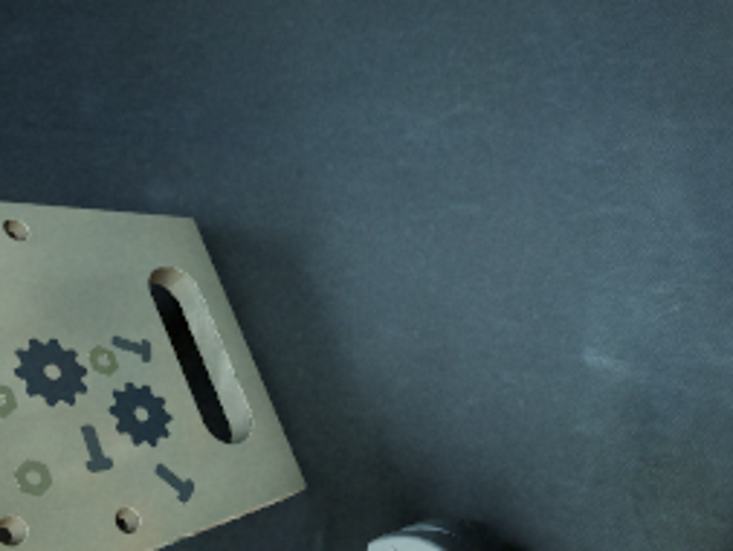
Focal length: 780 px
Please tell me the depth of pixel column 551, row 474 as seen from the camera. A rough figure will do. 26cm
Please tell me the depth of pixel column 407, row 239 as seen from the camera. A rough figure will do. 30cm
Please tell me the depth of pixel column 1, row 401 as seen from the camera. A rough figure will do. 24cm
Please tell me the depth of pixel column 404, row 445 as seen from the camera. A rough figure will do. 30cm
